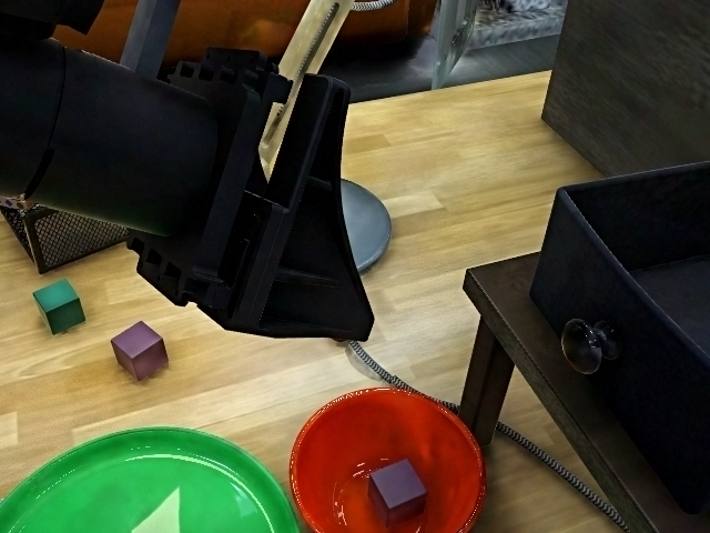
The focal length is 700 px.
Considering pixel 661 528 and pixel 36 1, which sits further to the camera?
pixel 661 528

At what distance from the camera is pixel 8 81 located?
213 mm

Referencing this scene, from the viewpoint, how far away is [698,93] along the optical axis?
1.851 ft

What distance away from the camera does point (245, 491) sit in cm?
40.4

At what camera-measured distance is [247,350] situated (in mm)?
520

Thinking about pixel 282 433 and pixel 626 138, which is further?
pixel 626 138

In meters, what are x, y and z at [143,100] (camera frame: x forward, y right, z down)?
(0.243, -0.073, -0.057)

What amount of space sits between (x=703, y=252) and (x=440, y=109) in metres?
0.443

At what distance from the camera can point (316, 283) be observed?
0.289 metres

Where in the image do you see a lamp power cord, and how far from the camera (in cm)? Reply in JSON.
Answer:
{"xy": [620, 522], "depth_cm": 42.4}

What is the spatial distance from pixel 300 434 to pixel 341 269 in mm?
144

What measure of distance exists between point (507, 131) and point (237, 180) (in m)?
0.551

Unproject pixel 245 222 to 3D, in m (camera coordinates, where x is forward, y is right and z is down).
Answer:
(0.265, -0.041, -0.017)

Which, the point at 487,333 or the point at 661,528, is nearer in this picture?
the point at 661,528

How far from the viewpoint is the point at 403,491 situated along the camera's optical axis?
1.339 ft

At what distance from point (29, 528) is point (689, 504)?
330mm

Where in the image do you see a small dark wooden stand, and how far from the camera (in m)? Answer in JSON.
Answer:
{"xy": [525, 348], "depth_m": 0.336}

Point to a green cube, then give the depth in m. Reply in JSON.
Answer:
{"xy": [58, 317], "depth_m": 0.517}

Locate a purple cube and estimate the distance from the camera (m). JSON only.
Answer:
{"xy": [137, 345], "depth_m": 0.487}

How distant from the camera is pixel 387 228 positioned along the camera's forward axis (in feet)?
2.005

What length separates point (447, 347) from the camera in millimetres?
528
